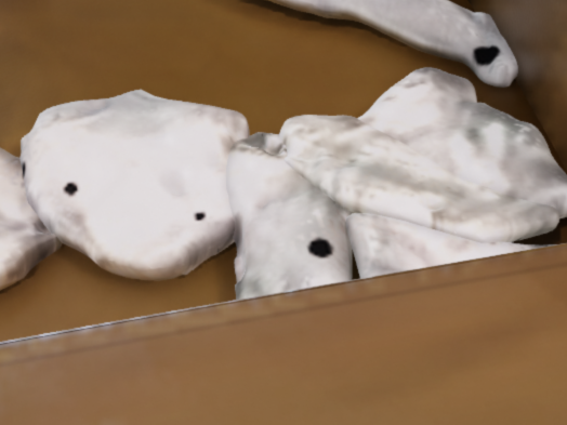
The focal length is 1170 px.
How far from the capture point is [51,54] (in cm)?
74.8

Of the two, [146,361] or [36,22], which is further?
[36,22]

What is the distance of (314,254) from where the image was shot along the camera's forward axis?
56.5cm

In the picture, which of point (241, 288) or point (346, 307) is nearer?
point (346, 307)

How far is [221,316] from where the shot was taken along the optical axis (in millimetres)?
283

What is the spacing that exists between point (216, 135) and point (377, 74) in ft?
0.510

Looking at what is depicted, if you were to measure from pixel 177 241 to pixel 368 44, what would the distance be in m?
0.236

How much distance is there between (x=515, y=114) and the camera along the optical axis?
707 millimetres

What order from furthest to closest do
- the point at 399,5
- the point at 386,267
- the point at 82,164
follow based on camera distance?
1. the point at 399,5
2. the point at 82,164
3. the point at 386,267

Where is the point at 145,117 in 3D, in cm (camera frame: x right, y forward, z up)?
(-7.5, 63.6, 5.2)

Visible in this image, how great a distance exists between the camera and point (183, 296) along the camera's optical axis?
1.955ft

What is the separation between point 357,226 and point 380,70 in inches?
7.59

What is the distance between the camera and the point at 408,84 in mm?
673

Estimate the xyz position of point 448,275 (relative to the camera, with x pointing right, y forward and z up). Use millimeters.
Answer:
(41, 290, -15)

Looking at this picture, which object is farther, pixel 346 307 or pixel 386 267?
pixel 386 267

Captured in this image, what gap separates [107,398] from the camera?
0.872ft

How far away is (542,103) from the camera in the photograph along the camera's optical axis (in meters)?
0.691

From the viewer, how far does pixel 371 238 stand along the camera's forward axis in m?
0.568

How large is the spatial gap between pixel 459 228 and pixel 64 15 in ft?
1.124

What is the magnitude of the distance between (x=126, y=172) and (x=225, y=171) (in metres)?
0.052

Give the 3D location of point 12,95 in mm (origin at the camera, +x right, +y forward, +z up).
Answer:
(-166, 717, 72)

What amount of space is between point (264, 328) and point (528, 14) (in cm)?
45.7

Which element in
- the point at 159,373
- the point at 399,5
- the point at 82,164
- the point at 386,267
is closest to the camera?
the point at 159,373
